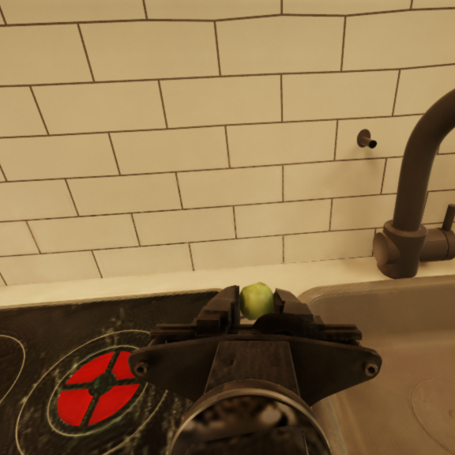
From the tips of the fingers, how far forward along the approach axis is the tap at (404,253)? Report lengths in cm. Digits only.
7.8
From the tips of the fingers, how far forward along the approach axis is the tap lever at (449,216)? Report lengths in cm. Digits only.
8.3
how much left or right till im lined up with the tap lever
Report lengths in cm.
right 18.0
Teleop question: on the wrist feed, do I drive up or down to aim at the tap lever?
up
